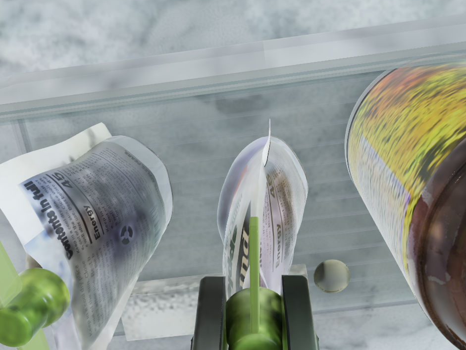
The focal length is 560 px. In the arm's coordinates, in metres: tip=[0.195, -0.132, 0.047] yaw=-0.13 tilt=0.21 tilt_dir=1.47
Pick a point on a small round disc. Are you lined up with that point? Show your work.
Small round disc: pixel (330, 273)
Where the gripper would land: (256, 190)
Gap right in the image ~ 0.039 m
Gap up in the image ~ -0.056 m
Image right, in the arm's axes = (cos(yaw), sin(yaw)) = (cos(-0.13), sin(-0.13)) = (0.992, -0.130)
Image up, in the arm's axes = (-sin(yaw), cos(yaw)) = (0.130, 0.992)
Move = gap right * image right + gap up * image up = 0.039 * (0.992, -0.130) + (-0.056) * (0.130, 0.992) = (0.031, -0.061) m
New position = tip + move = (0.195, -0.132) + (0.031, -0.061) = (0.226, -0.193) m
Length of the move = sqrt(0.031**2 + (-0.061)**2) = 0.068 m
Lined up (within 0.02 m)? 0.068 >= 0.02, so no
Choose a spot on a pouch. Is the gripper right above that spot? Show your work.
Pouch: pixel (86, 228)
Where the gripper would land: (256, 190)
Gap right in the image ~ -0.059 m
Gap up in the image ~ 0.002 m
Image right, in the arm's axes = (cos(yaw), sin(yaw)) = (cos(-0.13), sin(-0.13)) = (0.992, -0.130)
Image up, in the arm's axes = (-sin(yaw), cos(yaw)) = (0.130, 0.992)
Move = gap right * image right + gap up * image up = -0.059 * (0.992, -0.130) + 0.002 * (0.130, 0.992) = (-0.058, 0.010) m
New position = tip + move = (0.195, -0.132) + (-0.058, 0.010) = (0.137, -0.122) m
Length of the move = sqrt((-0.058)**2 + 0.010**2) = 0.059 m
Lined up (within 0.02 m)? 0.059 >= 0.02, so no
